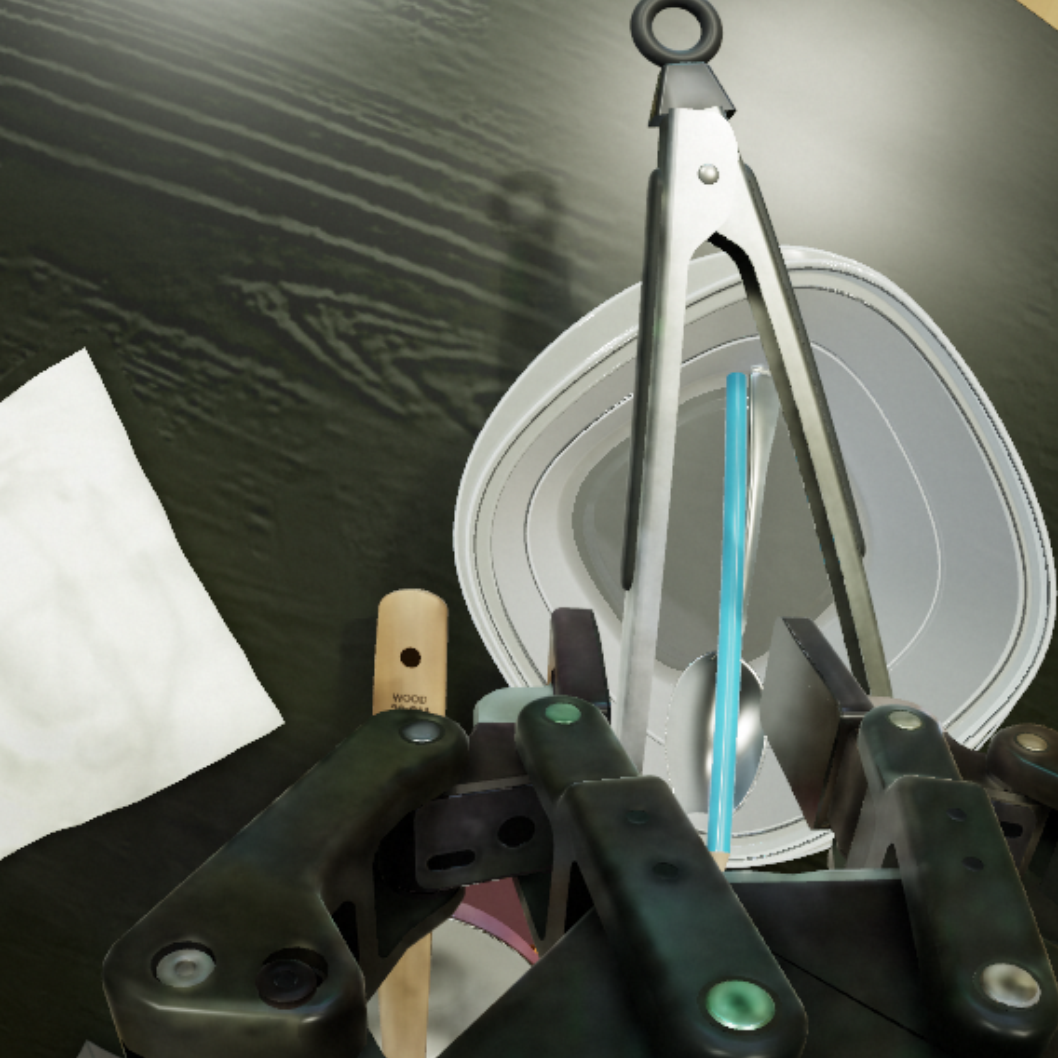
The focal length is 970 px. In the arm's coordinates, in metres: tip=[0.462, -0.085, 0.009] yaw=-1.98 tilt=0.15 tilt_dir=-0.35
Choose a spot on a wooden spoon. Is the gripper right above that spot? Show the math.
Wooden spoon: pixel (397, 677)
Where the gripper would land: (628, 577)
Offset right in the image ≈ -0.062 m
Offset up in the image ≈ -0.043 m
Image right, in the arm's axes = (cos(yaw), sin(yaw)) = (cos(-1.98), sin(-1.98)) = (-0.398, -0.917)
Image up, in the arm's axes = (-sin(yaw), cos(yaw)) = (0.917, -0.398)
Move = offset right · image right + offset up · image up = -0.062 · (-0.398, -0.917) + (-0.043) · (0.917, -0.398) = (-0.015, 0.074) m
Target = tip + move = (0.462, -0.085) + (-0.015, 0.074) = (0.447, -0.011) m
Distance to move = √((-0.015)² + 0.074²) = 0.076 m
Lined up (within 0.02 m)? 0.076 ≥ 0.02, so no
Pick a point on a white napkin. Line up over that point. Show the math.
White napkin: pixel (108, 634)
Where the gripper would land: (628, 577)
Offset right in the image ≈ -0.179 m
Offset up in the image ≈ -0.052 m
Image right, in the arm's axes = (cos(yaw), sin(yaw)) = (cos(-1.98), sin(-1.98)) = (-0.398, -0.917)
Image up, in the arm's axes = (-sin(yaw), cos(yaw)) = (0.917, -0.398)
Move = offset right · image right + offset up · image up = -0.179 · (-0.398, -0.917) + (-0.052) · (0.917, -0.398) = (0.024, 0.185) m
Target = tip + move = (0.462, -0.085) + (0.024, 0.185) = (0.486, 0.100) m
Distance to move = √(0.024² + 0.185²) = 0.187 m
Already lined up (within 0.02 m)? 0.187 ≥ 0.02, so no
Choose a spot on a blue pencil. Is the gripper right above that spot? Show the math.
Blue pencil: pixel (727, 684)
Where the gripper would land: (628, 577)
Offset right in the image ≈ 0.038 m
Offset up in the image ≈ -0.039 m
Image right, in the arm's axes = (cos(yaw), sin(yaw)) = (cos(-1.98), sin(-1.98)) = (-0.398, -0.917)
Image up, in the arm's axes = (-sin(yaw), cos(yaw)) = (0.917, -0.398)
Move = offset right · image right + offset up · image up = 0.038 · (-0.398, -0.917) + (-0.039) · (0.917, -0.398) = (-0.051, -0.019) m
Target = tip + move = (0.462, -0.085) + (-0.051, -0.019) = (0.411, -0.104) m
Distance to move = √((-0.051)² + (-0.019)²) = 0.054 m
Lined up (within 0.02 m)? 0.054 ≥ 0.02, so no
